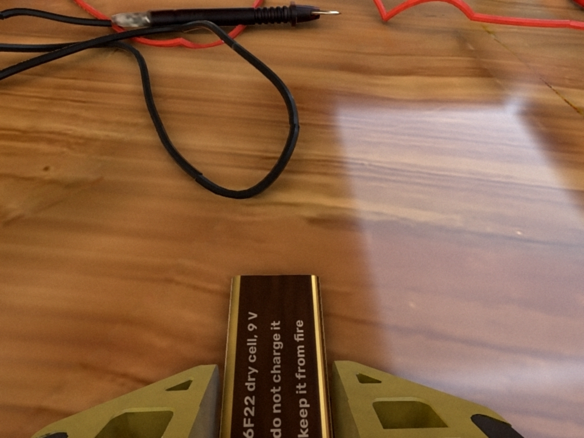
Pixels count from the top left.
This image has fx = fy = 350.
The black probe cable at (x=75, y=47) has a depth from the camera of 16.7 cm.
I need to move sideways to line up with the red probe cable at (x=568, y=25), and the move is 15.4 cm right.
The planar move that aligns the end effector with the black probe cable at (x=75, y=47) is 9.4 cm left and 8.4 cm up.
From where the picture was taken, the red probe cable at (x=568, y=25) is about 18.3 cm away.
